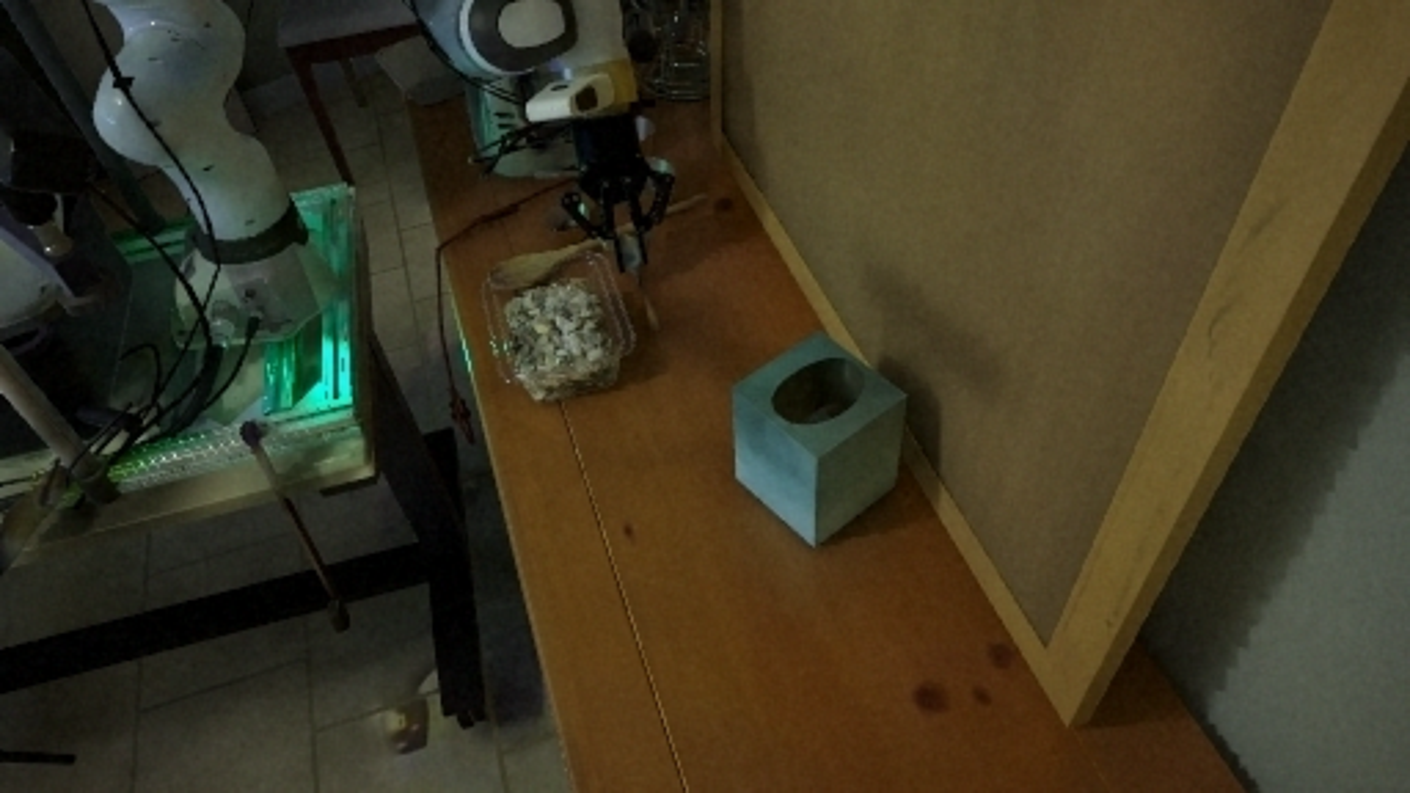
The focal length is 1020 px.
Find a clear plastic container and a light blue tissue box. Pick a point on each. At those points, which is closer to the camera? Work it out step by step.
Clear plastic container: at (502, 284), depth ≈ 115.5 cm
Light blue tissue box: at (827, 425), depth ≈ 88.5 cm
Compare the depths: 88.5 < 115.5
Answer: light blue tissue box
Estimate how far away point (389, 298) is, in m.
2.601
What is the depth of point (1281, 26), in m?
0.469
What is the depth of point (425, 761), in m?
1.762
